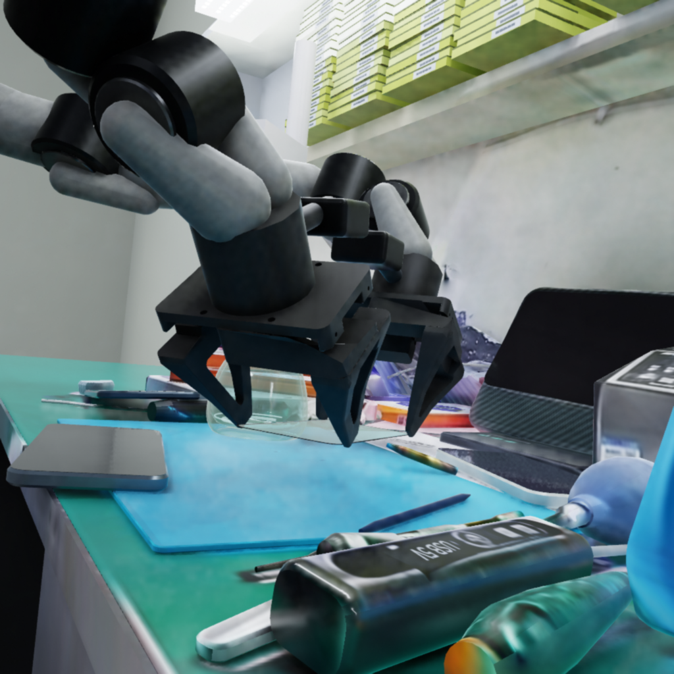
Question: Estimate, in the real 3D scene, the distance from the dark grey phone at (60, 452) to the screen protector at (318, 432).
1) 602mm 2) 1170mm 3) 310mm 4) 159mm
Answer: 4) 159mm

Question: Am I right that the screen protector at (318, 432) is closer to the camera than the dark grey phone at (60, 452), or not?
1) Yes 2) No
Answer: 2) No

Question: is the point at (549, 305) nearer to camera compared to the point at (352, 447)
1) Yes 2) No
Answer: 2) No

